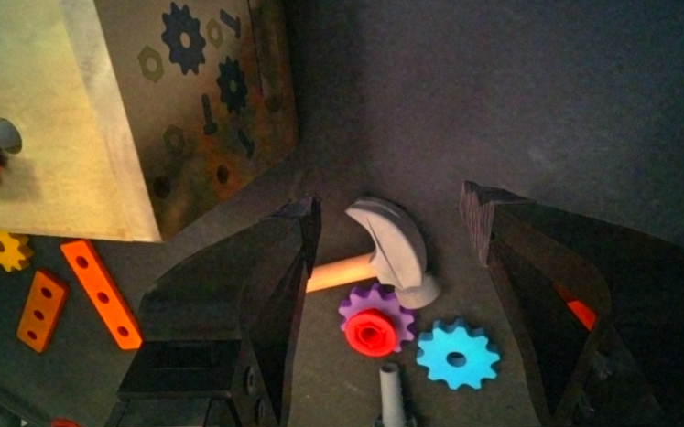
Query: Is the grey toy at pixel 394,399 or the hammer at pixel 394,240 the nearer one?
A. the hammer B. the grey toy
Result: A
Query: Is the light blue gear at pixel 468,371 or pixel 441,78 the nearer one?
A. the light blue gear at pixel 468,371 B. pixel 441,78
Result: B
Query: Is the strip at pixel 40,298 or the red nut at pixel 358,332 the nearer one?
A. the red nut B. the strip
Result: A
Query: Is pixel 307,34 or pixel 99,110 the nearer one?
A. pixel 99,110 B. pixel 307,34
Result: A
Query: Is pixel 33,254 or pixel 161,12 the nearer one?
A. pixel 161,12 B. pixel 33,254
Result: A
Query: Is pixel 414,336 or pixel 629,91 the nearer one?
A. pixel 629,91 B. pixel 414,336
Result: A
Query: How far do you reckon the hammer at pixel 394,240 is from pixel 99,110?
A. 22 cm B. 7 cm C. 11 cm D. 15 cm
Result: D
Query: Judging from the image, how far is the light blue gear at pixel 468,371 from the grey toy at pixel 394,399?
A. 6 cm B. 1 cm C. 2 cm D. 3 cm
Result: A
